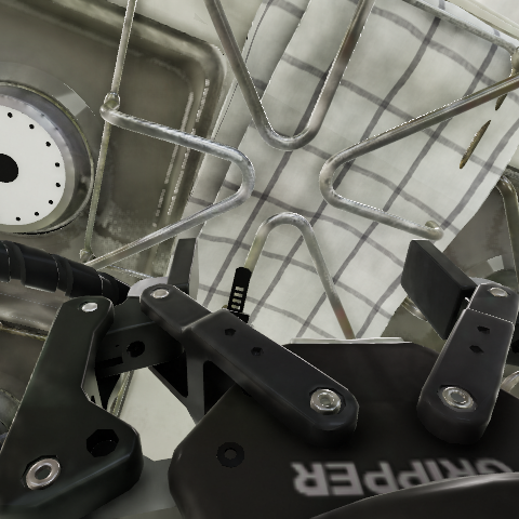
axial distance tip to the grate at column 514, row 83: 55 millimeters
the grate at column 514, row 83 lateral side relative to the gripper: Right
wrist image vertical delta from the tool axis to the grate at column 514, row 83: Up 60 millimeters
the surface at column 433, row 345 left or right of hand: Right
